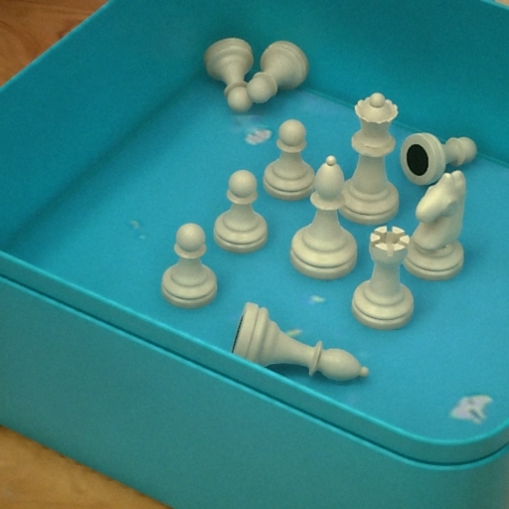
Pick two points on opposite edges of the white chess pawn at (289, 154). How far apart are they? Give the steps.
Physical size ≈ 2.6 cm
Endpoints: (289, 120), (289, 200)
Size in pixels = 200 − 120 = 80 px
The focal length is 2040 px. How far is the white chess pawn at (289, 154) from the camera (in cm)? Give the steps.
Depth = focal length × physical size / size in pixels = 2040 × 2.6 / 80 = 66.3 cm
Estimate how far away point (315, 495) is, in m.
0.50
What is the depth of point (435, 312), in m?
0.60
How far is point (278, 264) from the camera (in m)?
0.61
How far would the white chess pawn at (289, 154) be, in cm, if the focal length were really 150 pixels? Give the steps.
Depth = focal length × physical size / size in pixels = 150 × 2.6 / 80 = 4.9 cm
